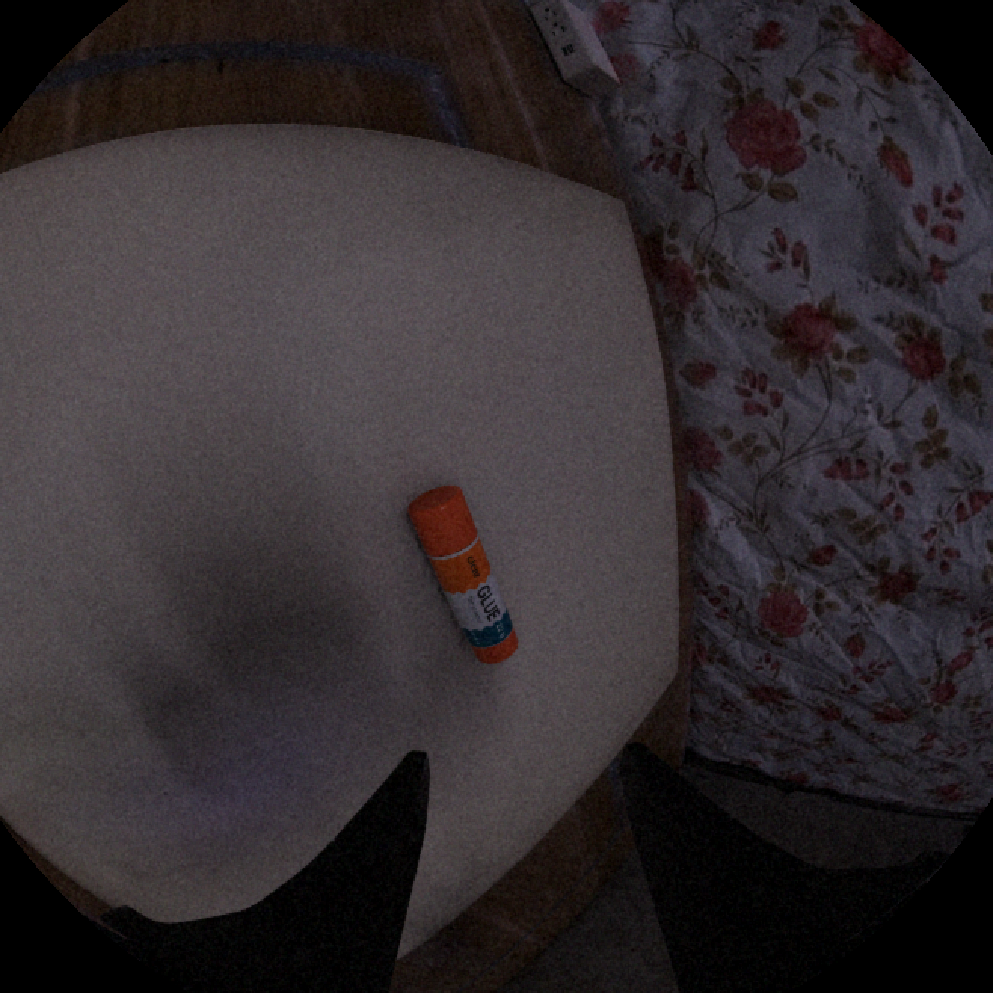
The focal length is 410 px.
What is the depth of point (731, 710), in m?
0.604
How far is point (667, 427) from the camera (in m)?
0.416
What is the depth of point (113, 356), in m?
0.105
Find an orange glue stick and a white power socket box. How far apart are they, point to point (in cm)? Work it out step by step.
Orange glue stick: at (486, 619), depth ≈ 20.9 cm
White power socket box: at (565, 33), depth ≈ 26.1 cm
Gap across the image ≈ 57.6 cm
Depth gap = 26.1 − 20.9 = 5.2 cm
Total distance = √(gap across the image² + depth gap²) = √(57.6² + 5.2²) = 57.8 cm
